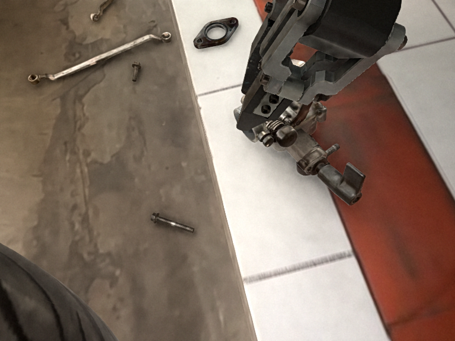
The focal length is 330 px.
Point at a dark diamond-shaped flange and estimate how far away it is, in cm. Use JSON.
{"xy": [219, 23], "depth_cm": 40.9}
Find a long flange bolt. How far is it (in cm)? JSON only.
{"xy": [154, 218], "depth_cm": 34.9}
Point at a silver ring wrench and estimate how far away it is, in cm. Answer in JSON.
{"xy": [98, 57], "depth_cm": 44.7}
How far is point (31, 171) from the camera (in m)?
0.40
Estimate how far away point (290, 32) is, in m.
0.12
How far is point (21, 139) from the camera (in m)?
0.41
